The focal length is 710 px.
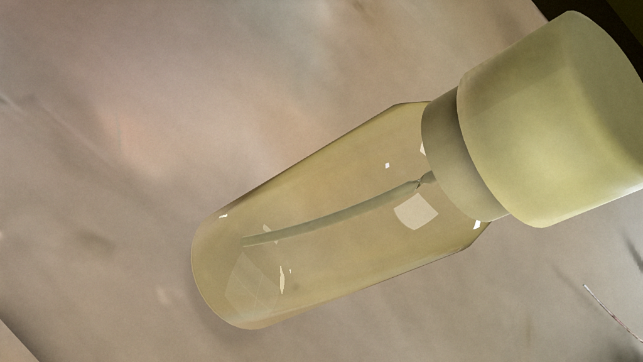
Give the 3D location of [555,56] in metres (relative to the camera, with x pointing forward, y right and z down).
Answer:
(0.102, 0.034, -0.018)

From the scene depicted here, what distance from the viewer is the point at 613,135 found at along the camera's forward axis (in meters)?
0.101

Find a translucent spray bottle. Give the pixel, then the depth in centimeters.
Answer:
(308, 211), 13.8 centimeters

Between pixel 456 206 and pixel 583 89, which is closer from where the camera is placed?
pixel 583 89

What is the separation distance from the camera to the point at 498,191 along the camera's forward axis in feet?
0.364

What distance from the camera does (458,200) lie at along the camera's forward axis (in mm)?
122

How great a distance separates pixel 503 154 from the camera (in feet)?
0.354

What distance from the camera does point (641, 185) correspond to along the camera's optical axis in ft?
0.350

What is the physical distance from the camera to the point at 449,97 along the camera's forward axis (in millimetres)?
123

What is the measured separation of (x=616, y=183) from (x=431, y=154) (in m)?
0.030

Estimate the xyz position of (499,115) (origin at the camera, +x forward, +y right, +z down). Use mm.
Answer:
(108, 27, -10)

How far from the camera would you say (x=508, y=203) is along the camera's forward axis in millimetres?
112

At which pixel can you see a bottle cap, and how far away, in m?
(576, 96), 0.099 m

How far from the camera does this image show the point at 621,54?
11.9 cm

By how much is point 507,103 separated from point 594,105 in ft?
0.042

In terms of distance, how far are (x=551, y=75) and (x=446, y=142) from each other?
0.023 m
